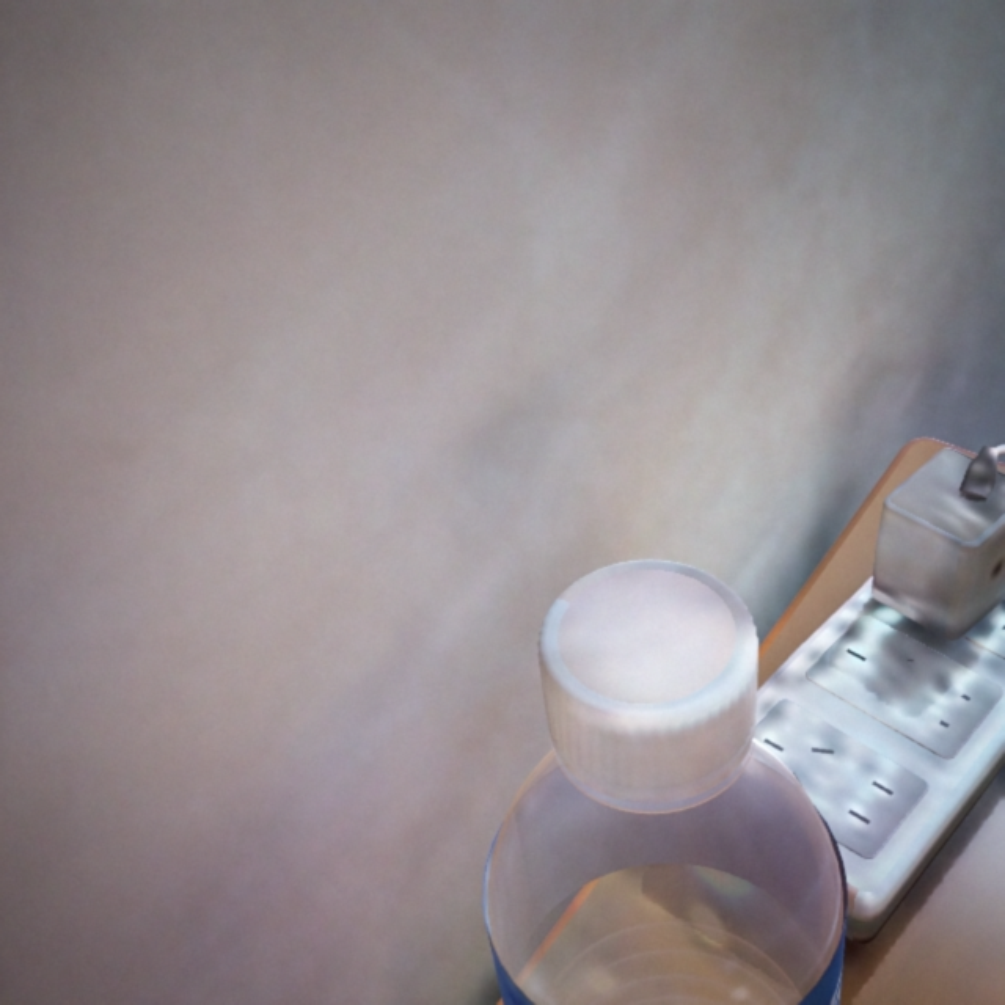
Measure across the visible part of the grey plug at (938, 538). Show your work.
Real size ≈ 5.6 cm
Edges: (938, 452), (938, 634)
Size in pixels = 634 - 452 = 182 px
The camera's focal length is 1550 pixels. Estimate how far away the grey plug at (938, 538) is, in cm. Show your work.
Distance = focal length × real size / size in pixels = 1550 × 5.6 / 182 = 47.7 cm
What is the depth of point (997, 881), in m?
0.450
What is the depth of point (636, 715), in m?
0.222
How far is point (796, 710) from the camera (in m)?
0.464
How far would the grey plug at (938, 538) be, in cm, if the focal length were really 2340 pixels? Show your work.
Distance = focal length × real size / size in pixels = 2340 × 5.6 / 182 = 72.0 cm
